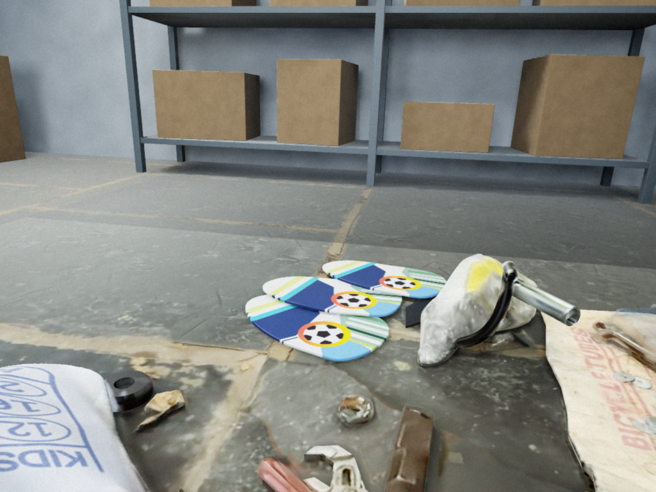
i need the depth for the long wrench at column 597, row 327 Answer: 72.5 cm
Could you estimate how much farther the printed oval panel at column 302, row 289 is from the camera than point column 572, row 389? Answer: 28.6 cm
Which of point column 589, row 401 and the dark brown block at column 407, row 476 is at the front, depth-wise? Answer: the dark brown block at column 407, row 476
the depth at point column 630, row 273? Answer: 106.0 cm
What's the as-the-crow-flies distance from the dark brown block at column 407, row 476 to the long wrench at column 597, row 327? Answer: 46.0 cm
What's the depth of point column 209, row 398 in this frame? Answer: 57.8 cm
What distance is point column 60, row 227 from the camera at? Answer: 127.4 cm
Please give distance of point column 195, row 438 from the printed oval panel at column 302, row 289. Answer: 40.6 cm
